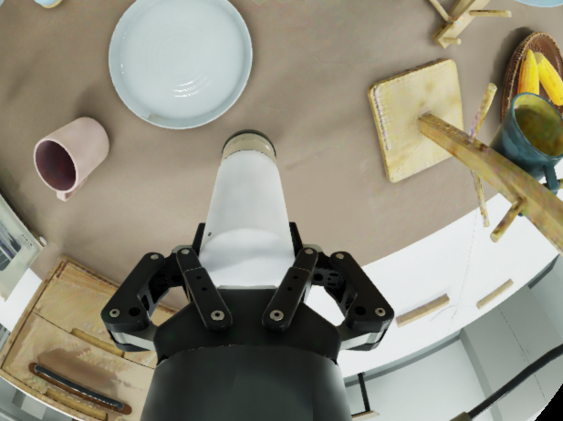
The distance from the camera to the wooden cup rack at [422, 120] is 12.1 inches.
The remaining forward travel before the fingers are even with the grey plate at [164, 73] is 6.2 inches.
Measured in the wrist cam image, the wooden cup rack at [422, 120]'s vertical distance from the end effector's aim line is 3.0 inches up.
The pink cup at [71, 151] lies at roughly 10.5 inches from the camera.
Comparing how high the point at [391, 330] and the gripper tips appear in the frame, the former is lower.
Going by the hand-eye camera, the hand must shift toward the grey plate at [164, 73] up.
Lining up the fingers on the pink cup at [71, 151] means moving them 8.4 inches left and 1.7 inches up.
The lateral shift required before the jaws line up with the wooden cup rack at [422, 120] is 9.8 inches right.
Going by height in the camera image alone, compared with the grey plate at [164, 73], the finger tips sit lower.
